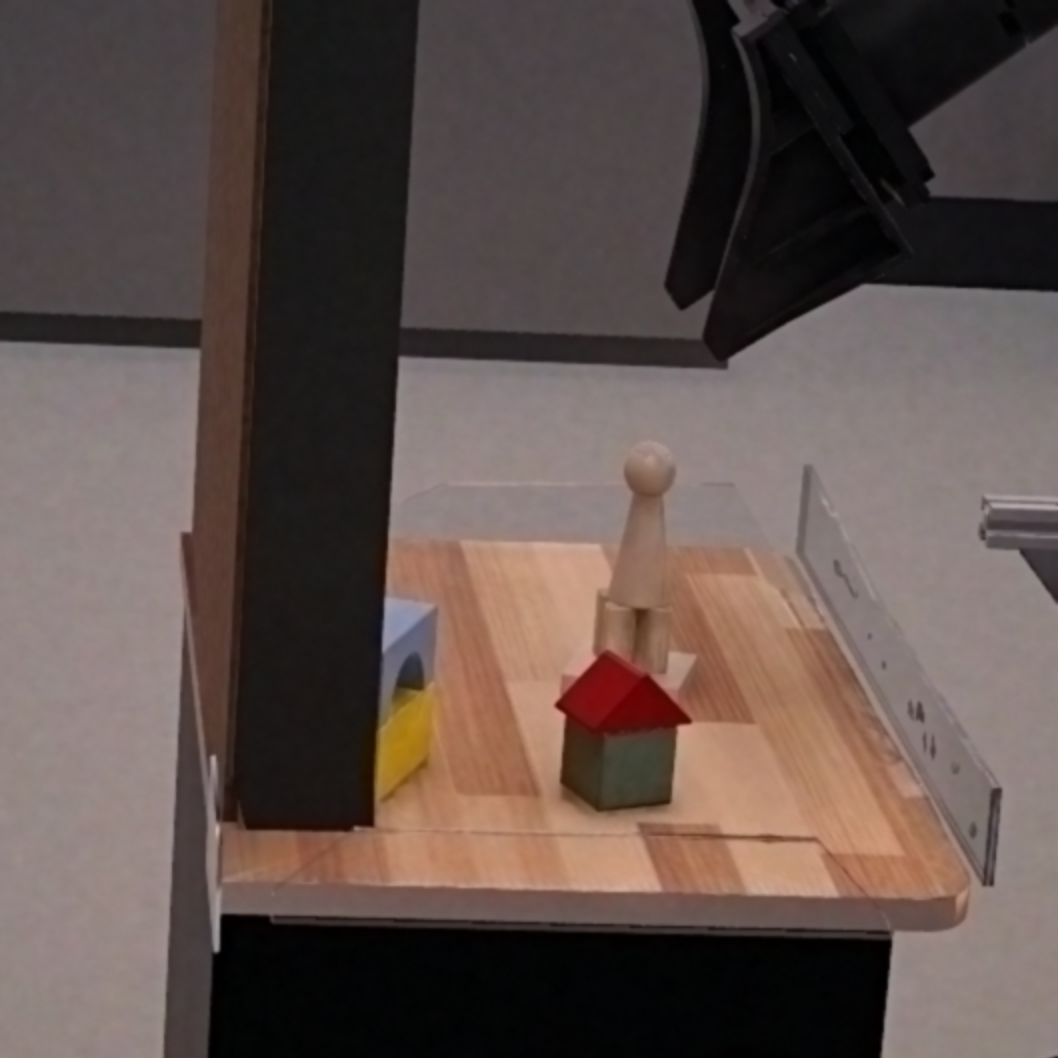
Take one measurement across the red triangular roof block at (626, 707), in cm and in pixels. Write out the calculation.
Actual span ~ 2.3 cm
Endpoints: (610, 731), (649, 676)
Apparent span = sqrt((649 - 610)**2 + (731 - 676)**2) = 67 px
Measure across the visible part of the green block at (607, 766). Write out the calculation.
Actual span ~ 4.0 cm
Endpoints: (562, 762), (673, 772)
Apparent span = sqrt((673 - 562)**2 + (772 - 762)**2) = 111 px
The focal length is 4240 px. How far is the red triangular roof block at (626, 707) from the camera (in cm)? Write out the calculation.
Depth = focal length * actual span / apparent span = 4240 * 2.3 / 67 = 145.6 cm
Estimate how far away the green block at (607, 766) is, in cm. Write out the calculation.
Depth = focal length * actual span / apparent span = 4240 * 4.0 / 111 = 152.8 cm
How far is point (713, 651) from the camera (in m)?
1.65
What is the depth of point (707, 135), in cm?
157.7
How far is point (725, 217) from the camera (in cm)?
158.7
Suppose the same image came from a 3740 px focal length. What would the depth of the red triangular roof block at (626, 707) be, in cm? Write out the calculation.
Depth = focal length * actual span / apparent span = 3740 * 2.3 / 67 = 128.4 cm
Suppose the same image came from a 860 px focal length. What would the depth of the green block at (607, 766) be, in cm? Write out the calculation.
Depth = focal length * actual span / apparent span = 860 * 4.0 / 111 = 31.0 cm
